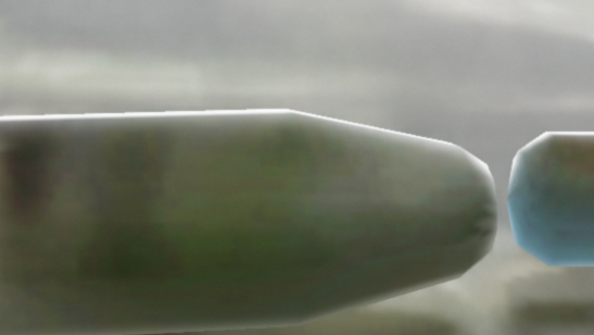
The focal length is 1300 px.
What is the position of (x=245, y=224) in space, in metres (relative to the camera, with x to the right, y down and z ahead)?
(-0.009, 0.010, 0.226)

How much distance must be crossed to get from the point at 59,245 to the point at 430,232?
6.7cm

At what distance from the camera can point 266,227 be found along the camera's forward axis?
8.93 inches

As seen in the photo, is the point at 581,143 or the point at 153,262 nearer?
the point at 153,262

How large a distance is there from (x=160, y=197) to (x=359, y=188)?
0.118 ft

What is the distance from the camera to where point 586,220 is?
9.69 inches

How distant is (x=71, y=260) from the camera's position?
0.221m

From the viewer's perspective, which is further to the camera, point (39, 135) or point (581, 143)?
point (581, 143)

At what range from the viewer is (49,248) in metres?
0.220

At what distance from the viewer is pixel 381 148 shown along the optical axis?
0.240m

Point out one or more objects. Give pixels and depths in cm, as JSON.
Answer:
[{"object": "blue capped bottle", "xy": [165, 198], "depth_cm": 22.4}]

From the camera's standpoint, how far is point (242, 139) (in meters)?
0.232

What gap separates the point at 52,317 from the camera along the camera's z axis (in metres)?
0.227

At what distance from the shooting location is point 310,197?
0.749 feet

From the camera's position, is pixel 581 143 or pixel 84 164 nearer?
pixel 84 164

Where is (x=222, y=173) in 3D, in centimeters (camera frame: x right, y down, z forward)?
(-1.3, 0.1, 22.7)
